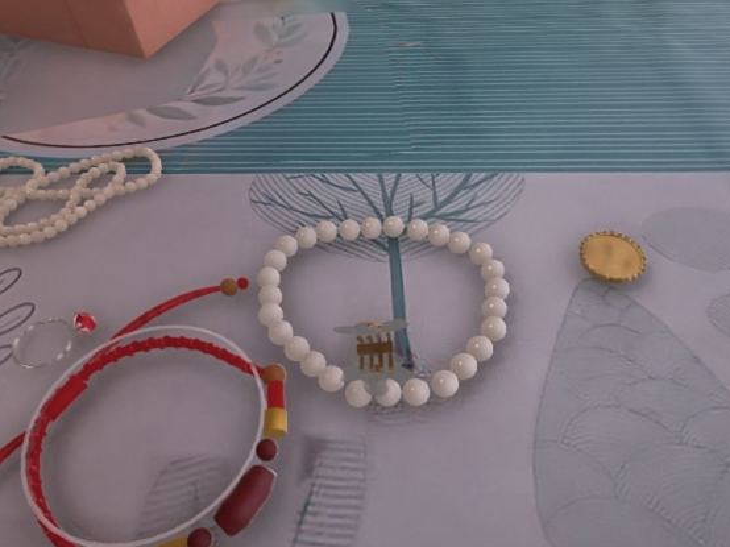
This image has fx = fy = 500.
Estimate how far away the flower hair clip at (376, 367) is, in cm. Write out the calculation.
Physical size ≈ 2.1 cm
Edge pixels: (370, 321), (380, 396)
Size in the image = √((380 - 370)² + (396 - 321)²) = 76 px
Depth = focal length × physical size / size in the image = 500 × 2.1 / 76 = 13.8 cm
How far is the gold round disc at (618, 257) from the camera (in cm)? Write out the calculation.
Physical size ≈ 2.0 cm
Edge pixels: (580, 257), (646, 257)
Size in the image = 646 - 580 = 66 px
Depth = focal length × physical size / size in the image = 500 × 2.0 / 66 = 15.2 cm
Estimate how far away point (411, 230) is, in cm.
16.8
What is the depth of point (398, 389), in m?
0.132
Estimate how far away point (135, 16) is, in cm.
24.3
